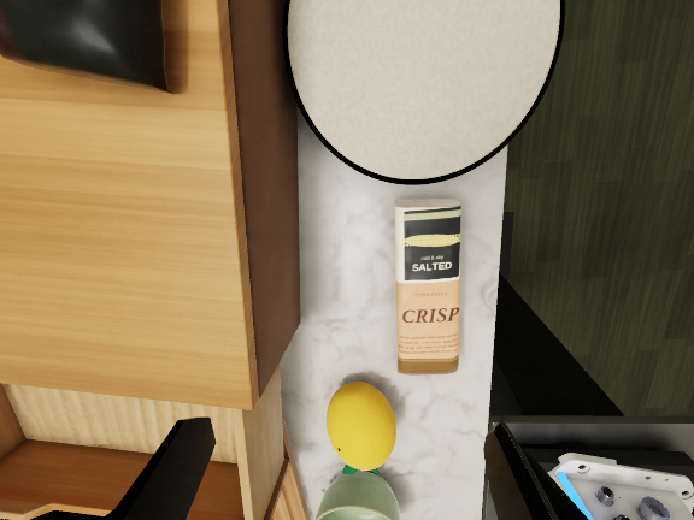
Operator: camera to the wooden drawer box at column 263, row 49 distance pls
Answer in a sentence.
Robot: The distance between the lens and the wooden drawer box at column 263, row 49 is 20.2 cm.
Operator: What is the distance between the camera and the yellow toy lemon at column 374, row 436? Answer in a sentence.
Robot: The yellow toy lemon at column 374, row 436 lies at roughly 32.3 cm from the camera.
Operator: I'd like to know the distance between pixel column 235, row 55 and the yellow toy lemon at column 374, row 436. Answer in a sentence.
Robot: From pixel column 235, row 55 to the yellow toy lemon at column 374, row 436 it is 34.7 cm.
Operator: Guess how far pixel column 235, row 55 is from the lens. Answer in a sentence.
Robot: Measured from the camera, pixel column 235, row 55 is 17.0 cm away.
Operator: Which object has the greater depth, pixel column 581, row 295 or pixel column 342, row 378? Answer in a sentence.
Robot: Of pixel column 581, row 295 and pixel column 342, row 378, the one farther from the camera is pixel column 581, row 295.
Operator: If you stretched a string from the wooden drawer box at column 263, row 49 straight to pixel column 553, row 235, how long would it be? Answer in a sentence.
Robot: The segment joining the wooden drawer box at column 263, row 49 and pixel column 553, row 235 has a length of 126.6 cm.
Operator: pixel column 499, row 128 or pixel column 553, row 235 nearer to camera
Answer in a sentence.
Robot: Of pixel column 499, row 128 and pixel column 553, row 235, the camera is closer to pixel column 499, row 128.
